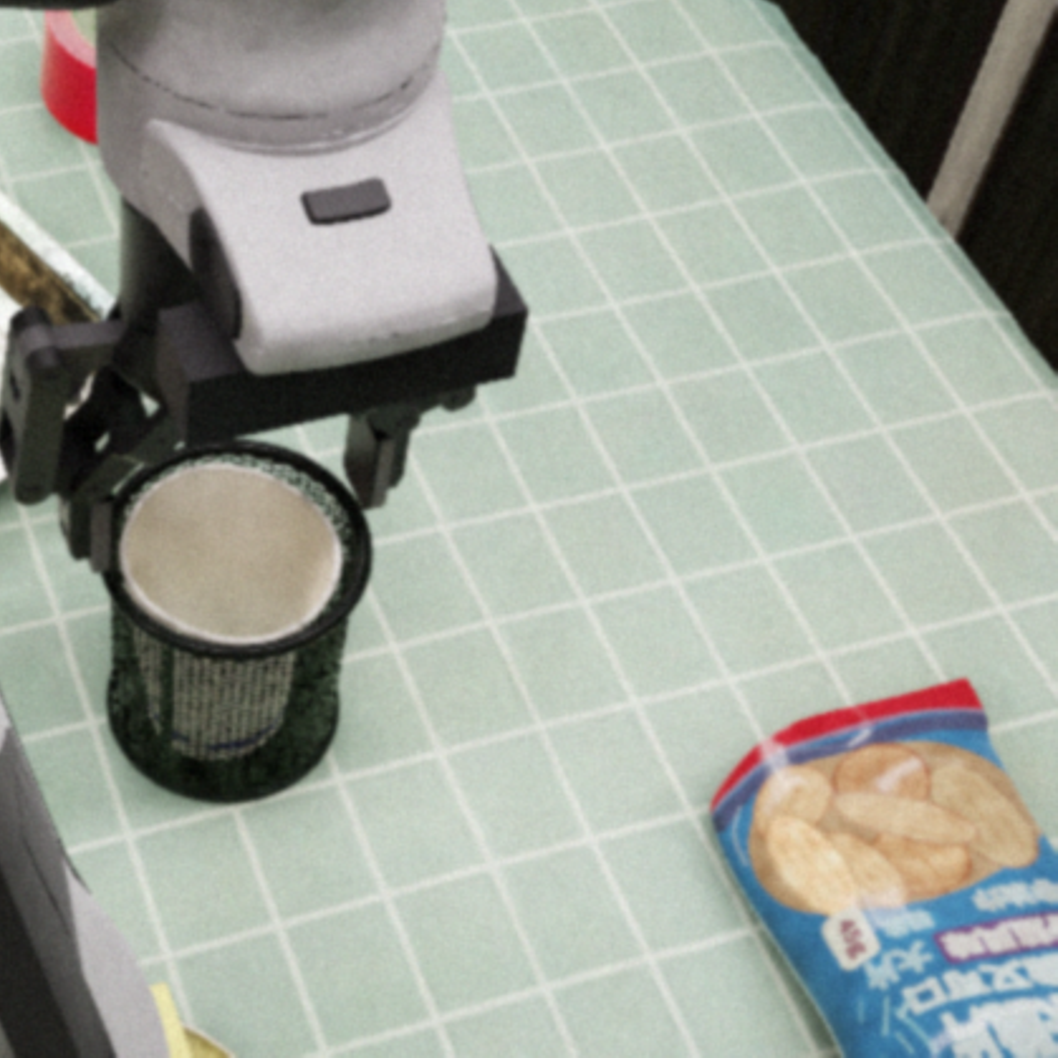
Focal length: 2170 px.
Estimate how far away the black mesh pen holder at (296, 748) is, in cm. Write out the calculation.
Physical span ~ 12.8 cm
Edges: (199, 802), (257, 441)
Span in the image = sqrt((257 - 199)**2 + (802 - 441)**2) = 366 px
Depth = focal length * physical span / span in the image = 2170 * 12.8 / 366 = 75.9 cm
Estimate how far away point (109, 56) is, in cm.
53.6
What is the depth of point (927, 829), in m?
0.728
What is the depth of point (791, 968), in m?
0.722
